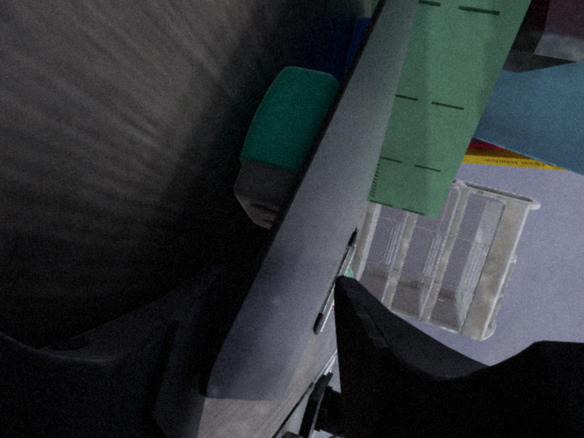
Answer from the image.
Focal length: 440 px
Operator: I need to know if the spot at 12,243 is closer than 4 centimeters to the camera. (yes/no)
Robot: No
Operator: In terms of distance from the camera, by what margin does the grey clipboard located at 342,158 exceed the spot at 106,70 (centimeters)?
Robot: Roughly 8.4 centimeters
Operator: Could you estimate how far the spot at 348,198 is from the camera (centimeters)?
Robot: Roughly 24.1 centimeters
